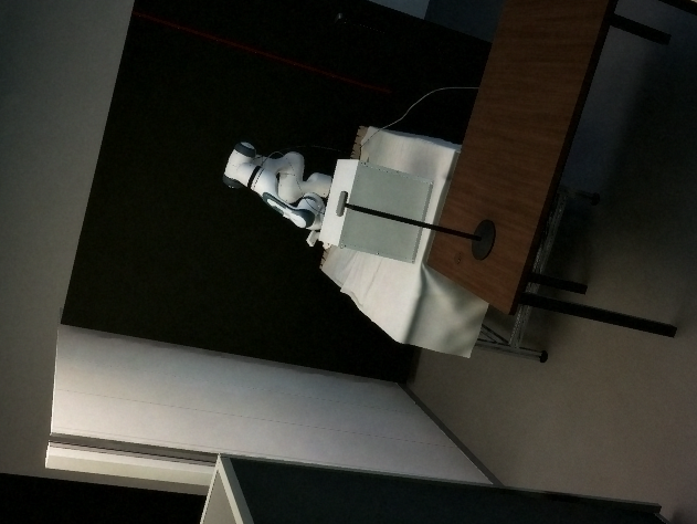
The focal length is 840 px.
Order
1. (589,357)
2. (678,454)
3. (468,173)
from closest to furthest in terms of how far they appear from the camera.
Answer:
(678,454)
(468,173)
(589,357)

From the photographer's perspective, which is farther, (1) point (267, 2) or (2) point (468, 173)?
(1) point (267, 2)

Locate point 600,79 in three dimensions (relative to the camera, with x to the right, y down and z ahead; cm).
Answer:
(114.4, -83.1, 383.4)

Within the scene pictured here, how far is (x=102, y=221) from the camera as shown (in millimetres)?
4216

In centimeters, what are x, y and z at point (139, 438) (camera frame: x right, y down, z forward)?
(-81.5, 68.8, 329.1)

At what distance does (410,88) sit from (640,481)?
237.6 cm

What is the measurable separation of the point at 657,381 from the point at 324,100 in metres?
2.23

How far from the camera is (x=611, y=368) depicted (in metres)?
3.36

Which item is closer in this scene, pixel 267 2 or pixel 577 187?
pixel 577 187

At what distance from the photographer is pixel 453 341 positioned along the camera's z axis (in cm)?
351.5

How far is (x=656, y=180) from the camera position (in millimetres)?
3337

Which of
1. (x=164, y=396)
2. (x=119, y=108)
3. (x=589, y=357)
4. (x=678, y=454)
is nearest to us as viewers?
(x=678, y=454)

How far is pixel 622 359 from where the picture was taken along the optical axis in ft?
10.85

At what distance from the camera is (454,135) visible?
4677 millimetres

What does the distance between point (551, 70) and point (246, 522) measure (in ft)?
5.86

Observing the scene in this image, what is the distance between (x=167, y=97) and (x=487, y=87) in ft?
5.58

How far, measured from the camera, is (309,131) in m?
4.42

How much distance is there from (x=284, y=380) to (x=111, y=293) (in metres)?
1.00

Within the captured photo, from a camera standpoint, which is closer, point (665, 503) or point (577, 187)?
point (665, 503)

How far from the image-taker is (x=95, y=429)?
10.690 ft

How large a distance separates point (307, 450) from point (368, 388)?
3.808 ft

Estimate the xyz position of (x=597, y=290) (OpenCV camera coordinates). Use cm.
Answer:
(104.3, 11.8, 354.2)

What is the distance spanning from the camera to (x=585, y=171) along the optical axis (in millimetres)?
3788
